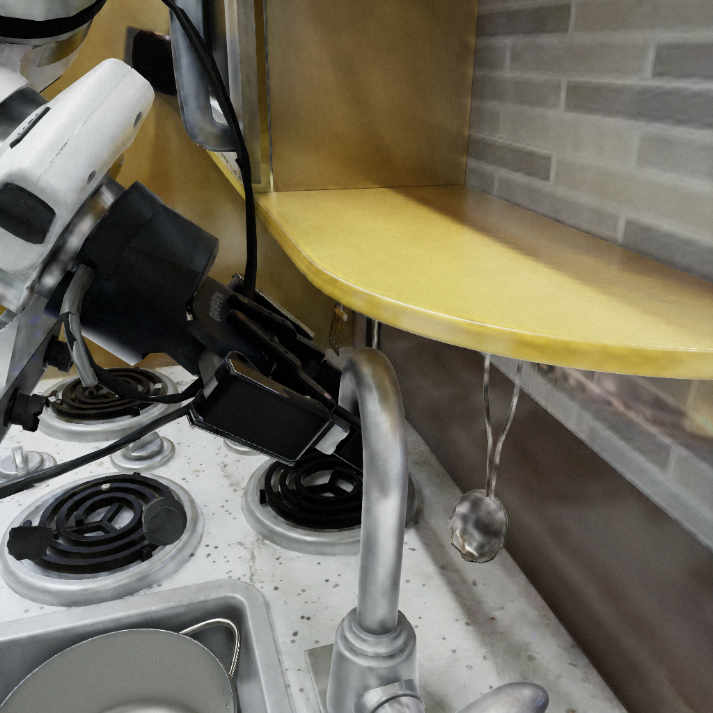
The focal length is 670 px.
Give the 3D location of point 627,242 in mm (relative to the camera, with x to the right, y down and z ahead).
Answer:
(113, -48, 280)

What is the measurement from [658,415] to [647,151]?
0.347ft

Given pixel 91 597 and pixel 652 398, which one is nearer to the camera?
pixel 652 398

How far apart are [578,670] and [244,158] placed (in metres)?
0.34

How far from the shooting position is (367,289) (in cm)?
22.5

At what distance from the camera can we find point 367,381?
0.29m

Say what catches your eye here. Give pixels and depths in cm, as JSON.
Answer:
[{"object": "faucet", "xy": [363, 398], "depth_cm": 28.6}, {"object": "hanging utensil", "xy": [482, 522], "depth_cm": 37.8}]

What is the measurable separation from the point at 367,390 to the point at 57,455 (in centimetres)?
39.5

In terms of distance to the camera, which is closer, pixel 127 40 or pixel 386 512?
pixel 386 512

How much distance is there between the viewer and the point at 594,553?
36.8 cm

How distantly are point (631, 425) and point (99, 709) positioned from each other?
14.17 inches

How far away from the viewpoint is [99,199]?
0.937 ft

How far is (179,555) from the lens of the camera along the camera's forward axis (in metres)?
0.45

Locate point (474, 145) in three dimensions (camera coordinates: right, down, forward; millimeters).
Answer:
(70, -126, 399)

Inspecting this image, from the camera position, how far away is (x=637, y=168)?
269mm

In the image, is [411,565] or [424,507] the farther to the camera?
[424,507]

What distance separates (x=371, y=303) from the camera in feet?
0.73

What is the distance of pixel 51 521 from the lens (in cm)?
47.6
